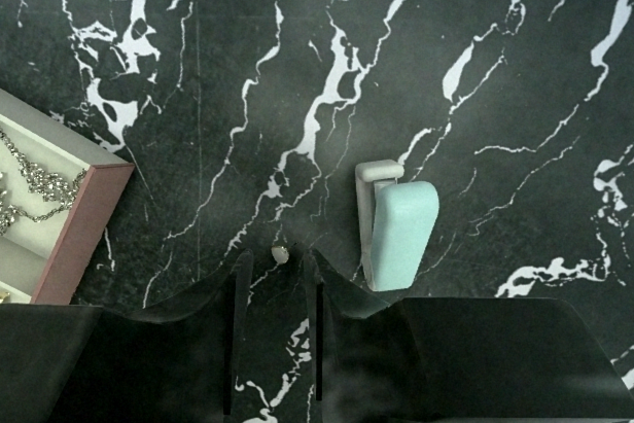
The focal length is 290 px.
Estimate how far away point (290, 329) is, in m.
0.180
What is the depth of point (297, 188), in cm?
16.0
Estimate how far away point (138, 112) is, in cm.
15.1
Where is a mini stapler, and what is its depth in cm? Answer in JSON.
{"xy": [392, 250], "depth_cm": 12.3}
